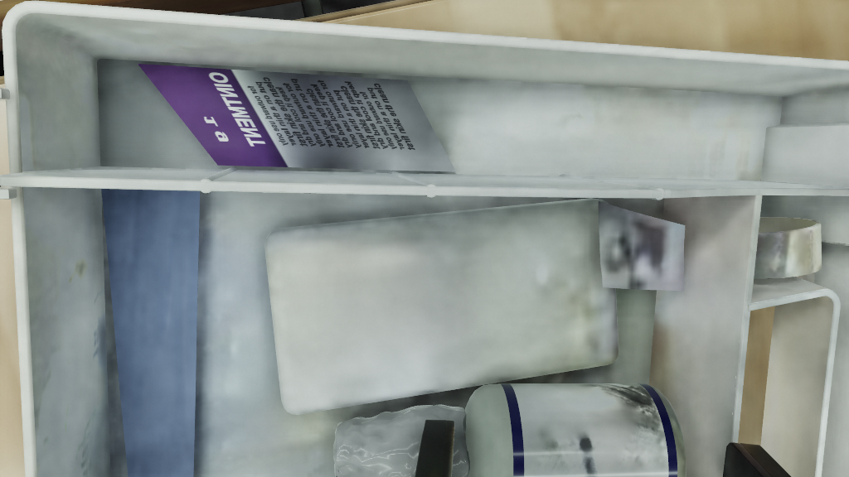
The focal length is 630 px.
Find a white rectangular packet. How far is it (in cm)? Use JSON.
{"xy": [390, 296], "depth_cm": 16.3}
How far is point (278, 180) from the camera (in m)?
0.121
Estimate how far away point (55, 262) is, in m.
0.130
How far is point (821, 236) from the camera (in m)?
0.172
